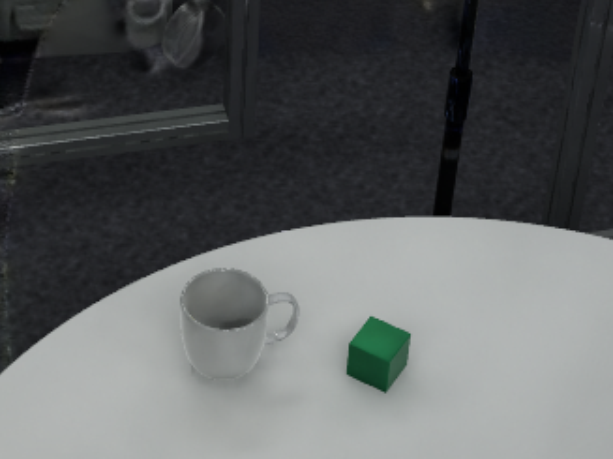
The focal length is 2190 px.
* **sensor-to-white mug @ (218, 343) distance:** 2.3 meters.
* **closer: the green cube @ (364, 362) or the surface at (15, 321):** The green cube @ (364, 362).
* **the surface at (269, 373) distance to camera:** 2.3 meters.
* **nearer the camera, the surface at (325, 188) or the surface at (370, 392):** The surface at (370, 392).
* **distance from camera to the surface at (300, 220):** 3.6 meters.
* **the surface at (128, 195) range from camera:** 3.6 meters.
* **the surface at (207, 177) camera range:** 3.6 meters.
